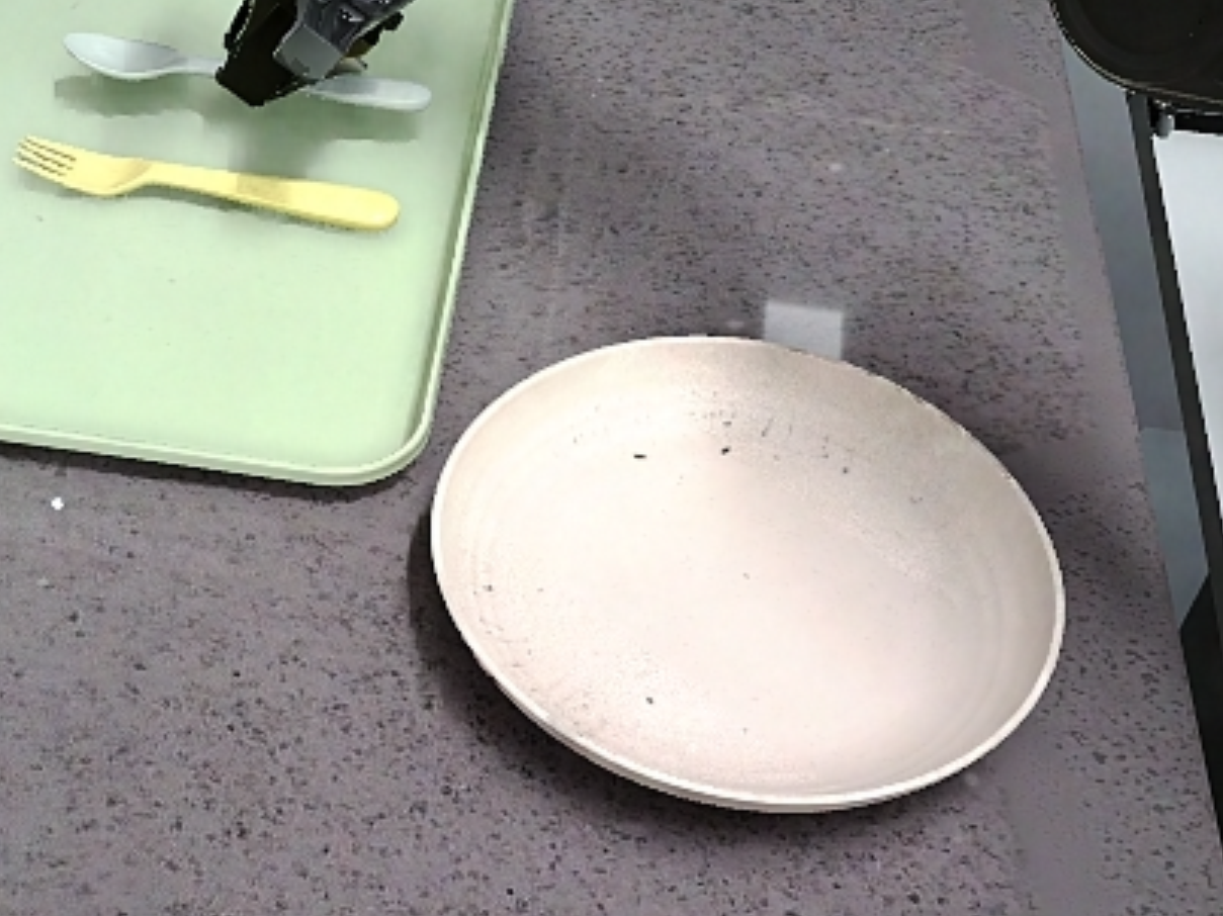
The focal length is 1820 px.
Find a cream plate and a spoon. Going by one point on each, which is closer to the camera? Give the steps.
Cream plate: at (802, 608), depth ~ 58.4 cm
Spoon: at (141, 62), depth ~ 77.4 cm
Comparison: 58.4 < 77.4
Closer: cream plate
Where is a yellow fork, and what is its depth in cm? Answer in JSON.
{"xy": [80, 162], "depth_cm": 74.7}
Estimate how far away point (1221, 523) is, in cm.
76.5
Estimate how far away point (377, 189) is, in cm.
74.7
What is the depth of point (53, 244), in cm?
71.7
